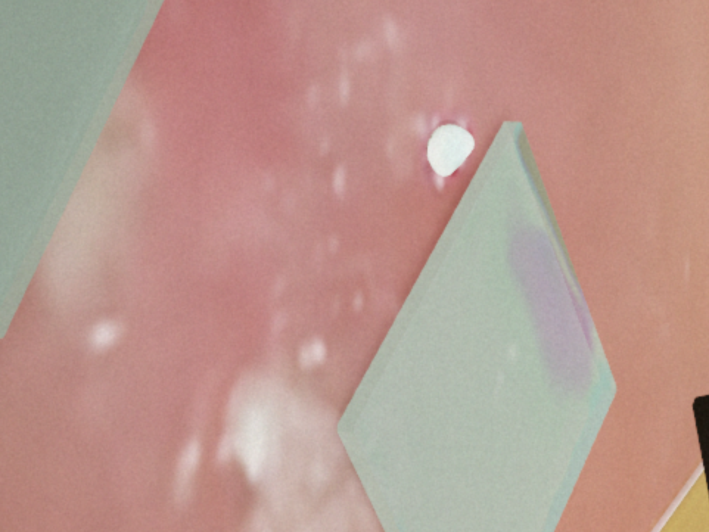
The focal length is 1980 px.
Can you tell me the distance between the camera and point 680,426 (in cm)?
42.5

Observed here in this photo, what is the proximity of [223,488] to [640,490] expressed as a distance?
0.495 ft

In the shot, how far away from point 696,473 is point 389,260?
146mm

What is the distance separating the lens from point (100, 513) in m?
0.256

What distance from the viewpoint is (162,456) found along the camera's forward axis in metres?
0.267

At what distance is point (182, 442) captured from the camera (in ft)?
0.887

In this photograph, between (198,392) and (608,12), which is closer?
(198,392)

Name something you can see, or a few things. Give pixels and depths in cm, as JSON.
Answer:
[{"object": "greenish tile", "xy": [441, 476], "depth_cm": 32.6}]

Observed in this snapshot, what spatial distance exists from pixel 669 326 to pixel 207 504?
0.167m

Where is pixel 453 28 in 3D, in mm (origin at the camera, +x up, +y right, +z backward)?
(39, 16, -330)

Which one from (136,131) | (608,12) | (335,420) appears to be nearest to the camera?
(136,131)

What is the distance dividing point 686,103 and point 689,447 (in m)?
0.075

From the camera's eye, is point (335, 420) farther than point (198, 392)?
Yes

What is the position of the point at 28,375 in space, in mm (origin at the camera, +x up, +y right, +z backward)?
(-13, -39, -243)

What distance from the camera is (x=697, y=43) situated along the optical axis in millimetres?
424

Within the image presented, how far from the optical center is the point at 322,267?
299mm

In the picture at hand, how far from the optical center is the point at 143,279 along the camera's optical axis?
10.31 inches

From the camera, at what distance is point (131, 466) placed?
261 mm
